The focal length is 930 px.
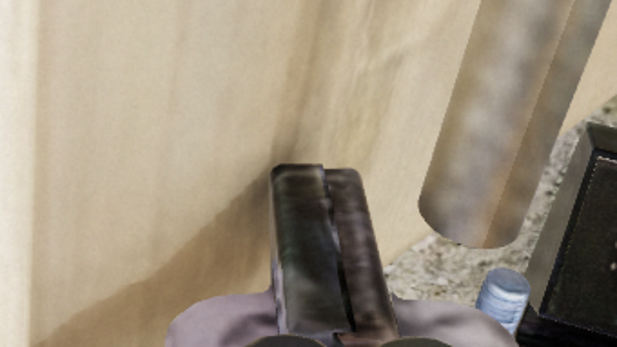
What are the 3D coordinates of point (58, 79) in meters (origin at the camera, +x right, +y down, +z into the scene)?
(-0.023, -0.009, 0.084)

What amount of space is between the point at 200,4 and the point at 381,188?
70 millimetres

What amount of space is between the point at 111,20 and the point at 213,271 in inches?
1.94

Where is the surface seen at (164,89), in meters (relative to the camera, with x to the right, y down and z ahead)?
(-0.015, -0.009, 0.097)

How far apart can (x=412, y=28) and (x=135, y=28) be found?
0.058m

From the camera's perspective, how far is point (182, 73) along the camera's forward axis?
9.9 centimetres

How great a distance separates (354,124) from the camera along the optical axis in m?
0.138

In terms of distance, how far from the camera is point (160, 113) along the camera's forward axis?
3.90 inches

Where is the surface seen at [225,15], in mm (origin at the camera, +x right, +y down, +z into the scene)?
(-9, -17, 99)

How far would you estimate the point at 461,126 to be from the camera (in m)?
0.100

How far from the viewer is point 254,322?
0.320 ft

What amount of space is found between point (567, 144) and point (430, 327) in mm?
728

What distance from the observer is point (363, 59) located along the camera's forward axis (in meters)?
0.130

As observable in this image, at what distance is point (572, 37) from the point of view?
0.300ft

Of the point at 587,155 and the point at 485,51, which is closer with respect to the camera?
the point at 485,51

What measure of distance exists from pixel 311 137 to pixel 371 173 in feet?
0.082

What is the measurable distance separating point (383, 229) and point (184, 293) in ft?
0.180

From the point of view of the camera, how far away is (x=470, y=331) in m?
0.099

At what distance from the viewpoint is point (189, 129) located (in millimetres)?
105
